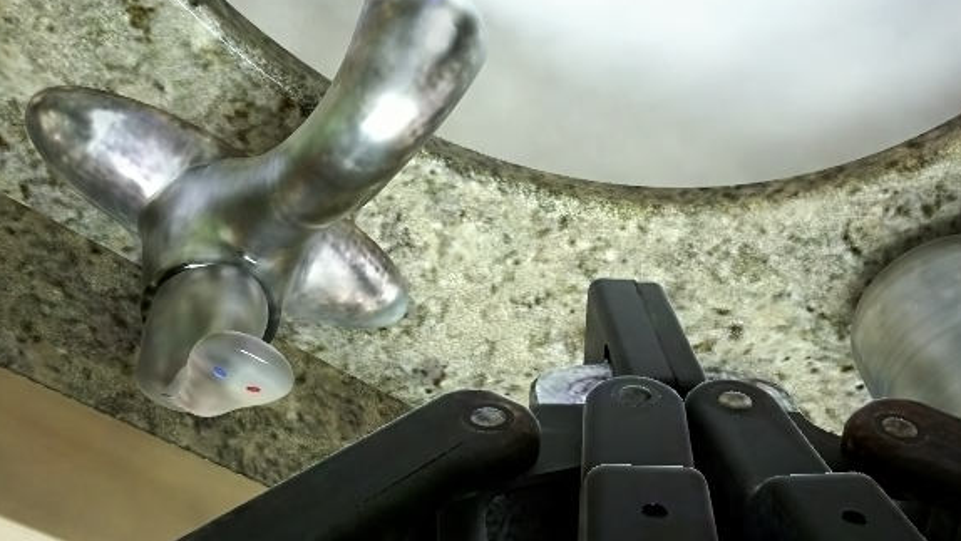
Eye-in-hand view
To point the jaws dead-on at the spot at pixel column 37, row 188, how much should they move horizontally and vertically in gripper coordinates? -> To center the spot at pixel column 37, row 188 on the tool axis, the gripper moves 7.2 in to the left and 2.1 in down.
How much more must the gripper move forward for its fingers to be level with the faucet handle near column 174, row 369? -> About 5.3 in along the axis.
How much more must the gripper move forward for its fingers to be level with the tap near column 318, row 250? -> About 9.0 in along the axis.
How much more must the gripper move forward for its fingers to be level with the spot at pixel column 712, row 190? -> About 10.1 in along the axis.
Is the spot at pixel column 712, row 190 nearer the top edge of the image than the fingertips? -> Yes.
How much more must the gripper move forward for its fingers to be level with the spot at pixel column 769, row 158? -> About 11.6 in along the axis.
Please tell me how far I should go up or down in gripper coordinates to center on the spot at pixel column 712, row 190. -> For the arm to point straight at the spot at pixel column 712, row 190, its up/down shift in gripper coordinates is 2.4 in down.
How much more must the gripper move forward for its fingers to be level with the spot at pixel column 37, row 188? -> About 9.4 in along the axis.
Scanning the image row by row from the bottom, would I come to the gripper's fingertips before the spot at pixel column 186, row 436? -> No.
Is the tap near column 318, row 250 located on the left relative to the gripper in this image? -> Yes.
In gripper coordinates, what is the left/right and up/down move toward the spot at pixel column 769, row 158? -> Aligning the claw with the spot at pixel column 769, row 158 in the tool frame takes 4.5 in to the right and 2.4 in down.
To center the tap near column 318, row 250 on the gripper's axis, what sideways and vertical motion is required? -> The gripper should go 3.0 in to the left and 3.0 in down.
